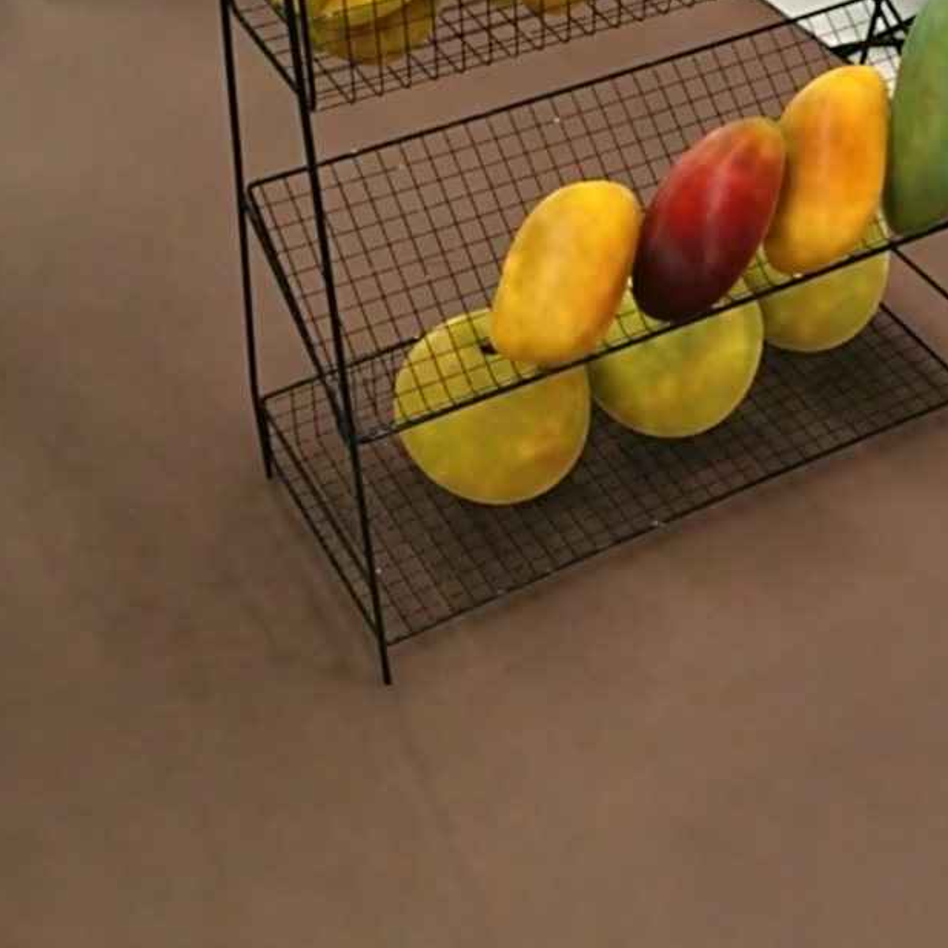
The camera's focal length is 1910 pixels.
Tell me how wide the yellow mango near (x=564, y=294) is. 6.4cm.
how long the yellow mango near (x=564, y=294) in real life 10.3cm.
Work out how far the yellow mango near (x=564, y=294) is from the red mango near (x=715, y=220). 9.0cm.
